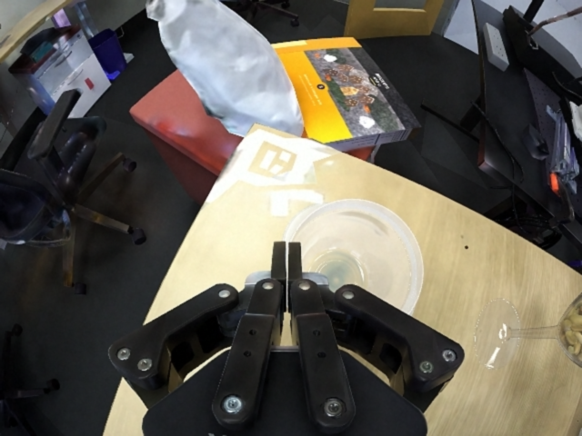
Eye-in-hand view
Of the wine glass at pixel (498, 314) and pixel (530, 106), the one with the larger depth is pixel (530, 106).
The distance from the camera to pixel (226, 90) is 0.360 metres.
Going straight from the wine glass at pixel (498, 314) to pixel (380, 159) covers 1.051 metres.
